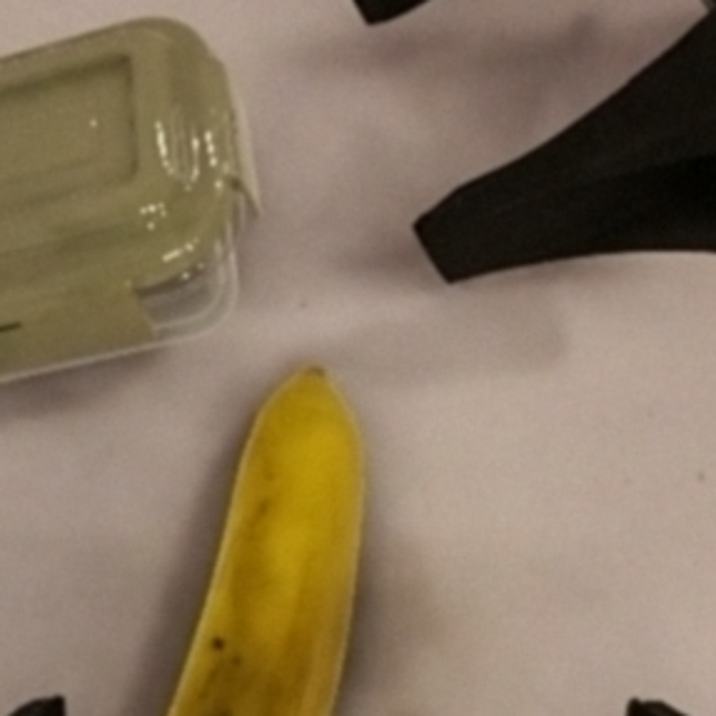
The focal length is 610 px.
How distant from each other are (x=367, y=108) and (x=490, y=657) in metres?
0.203

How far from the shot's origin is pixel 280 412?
0.160m

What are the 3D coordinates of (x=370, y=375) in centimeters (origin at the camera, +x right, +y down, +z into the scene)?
(0.2, 0.9, 20.0)

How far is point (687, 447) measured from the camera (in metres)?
0.181

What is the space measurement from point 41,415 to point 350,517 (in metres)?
0.119

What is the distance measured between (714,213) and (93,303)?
0.488 feet

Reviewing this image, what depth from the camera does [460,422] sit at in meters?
0.190

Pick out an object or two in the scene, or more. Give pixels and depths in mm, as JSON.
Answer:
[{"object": "green lid", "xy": [125, 116], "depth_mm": 180}]

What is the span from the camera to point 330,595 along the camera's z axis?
142 millimetres

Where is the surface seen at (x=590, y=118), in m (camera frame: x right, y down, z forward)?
(0.045, -0.046, 0.141)

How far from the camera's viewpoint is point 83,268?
0.158 m

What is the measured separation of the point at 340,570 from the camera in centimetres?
14.9

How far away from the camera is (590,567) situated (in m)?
0.166

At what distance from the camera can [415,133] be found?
9.80 inches

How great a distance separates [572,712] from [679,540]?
0.054 m
